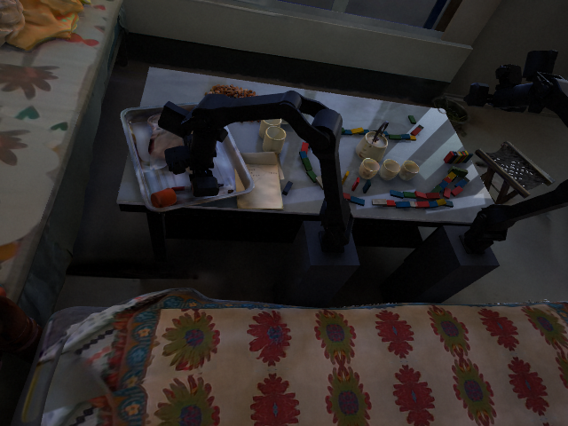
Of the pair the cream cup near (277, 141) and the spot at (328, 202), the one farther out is the cream cup near (277, 141).
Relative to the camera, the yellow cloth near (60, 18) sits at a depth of 1.31 meters.
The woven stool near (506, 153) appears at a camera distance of 1.72 meters.
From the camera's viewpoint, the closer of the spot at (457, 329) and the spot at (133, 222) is the spot at (457, 329).
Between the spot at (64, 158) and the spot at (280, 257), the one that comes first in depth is the spot at (64, 158).
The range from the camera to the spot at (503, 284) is 1.60 meters.
